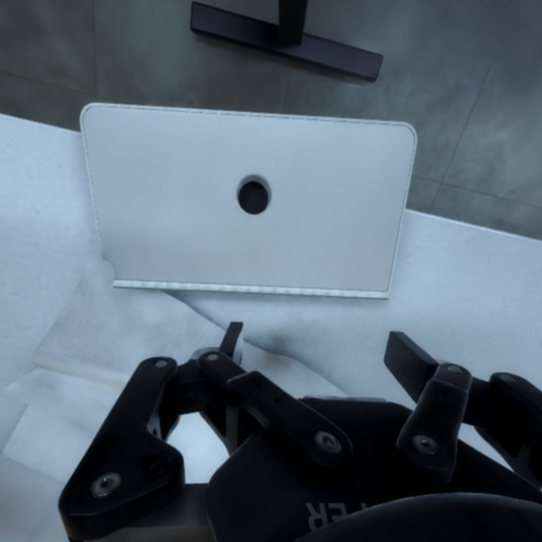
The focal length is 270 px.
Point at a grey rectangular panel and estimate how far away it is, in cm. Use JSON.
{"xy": [248, 211], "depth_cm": 16.6}
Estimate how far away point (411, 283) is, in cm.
19.8
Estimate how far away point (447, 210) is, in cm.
98.8
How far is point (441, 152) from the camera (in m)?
0.914
